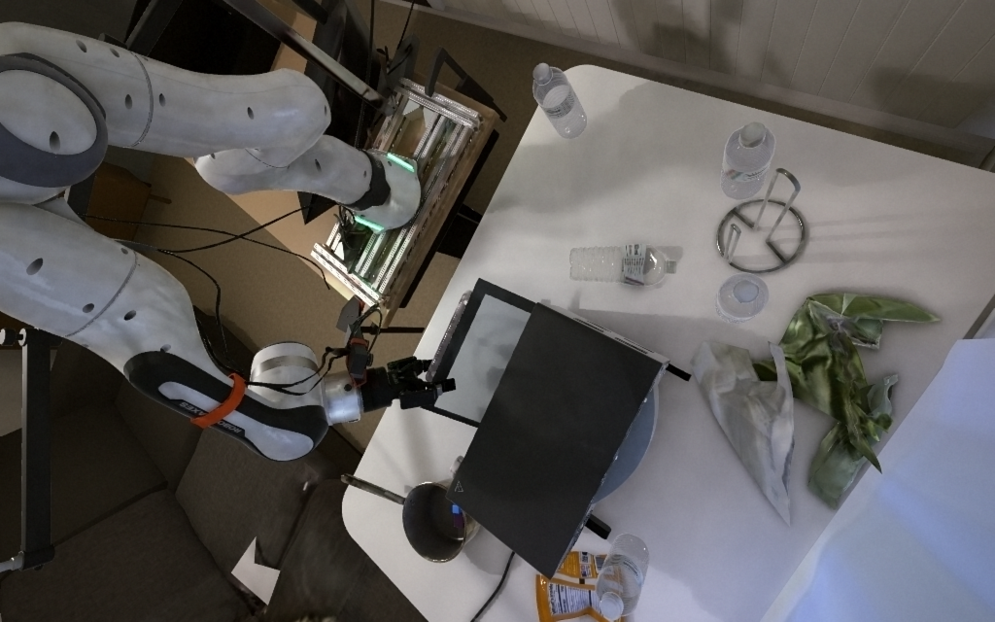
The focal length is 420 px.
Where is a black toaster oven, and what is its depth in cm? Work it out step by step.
Pixel: (523, 365)
Endpoints: (479, 523), (585, 318)
Size in pixels = √((585 − 479)² + (523 − 318)²) = 231 px
Actual size ≈ 36.3 cm
Distance from the camera = focal length × actual size ÷ size in pixels = 420 × 36.3 ÷ 231 = 66.0 cm
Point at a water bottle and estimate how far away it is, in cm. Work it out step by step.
Pixel: (619, 578)
Endpoints: (602, 566), (644, 580)
Size in pixels = √((644 − 602)² + (580 − 566)²) = 44 px
Actual size ≈ 6.7 cm
Distance from the camera = focal length × actual size ÷ size in pixels = 420 × 6.7 ÷ 44 = 64.0 cm
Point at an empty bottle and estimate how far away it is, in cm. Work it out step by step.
Pixel: (645, 270)
Endpoints: (570, 265), (677, 265)
Size in pixels = 677 − 570 = 107 px
Actual size ≈ 18.4 cm
Distance from the camera = focal length × actual size ÷ size in pixels = 420 × 18.4 ÷ 107 = 72.2 cm
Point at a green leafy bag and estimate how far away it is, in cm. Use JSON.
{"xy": [827, 342], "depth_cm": 60.7}
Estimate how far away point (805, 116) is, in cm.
132.9
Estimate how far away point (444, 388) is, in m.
0.764
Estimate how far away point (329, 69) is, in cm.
85.8
